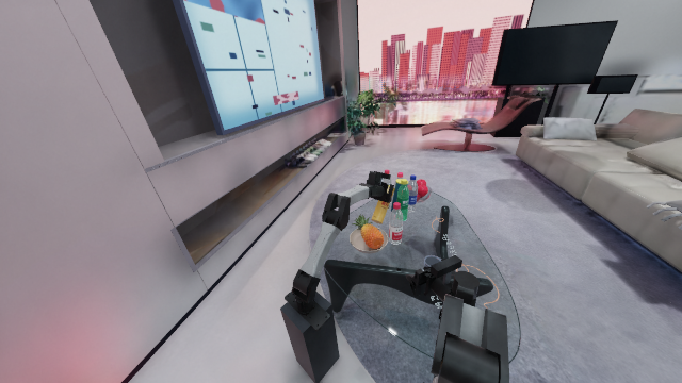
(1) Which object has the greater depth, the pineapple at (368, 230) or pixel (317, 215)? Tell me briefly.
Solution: Pixel (317, 215).
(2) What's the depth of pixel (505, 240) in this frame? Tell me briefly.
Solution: Estimated at 1584 millimeters.
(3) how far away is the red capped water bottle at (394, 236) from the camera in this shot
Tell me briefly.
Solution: The depth is 1066 millimeters.
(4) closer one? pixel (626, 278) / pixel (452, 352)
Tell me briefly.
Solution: It's pixel (452, 352).
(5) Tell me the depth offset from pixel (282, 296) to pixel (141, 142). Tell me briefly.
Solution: Close to -351 millimeters.
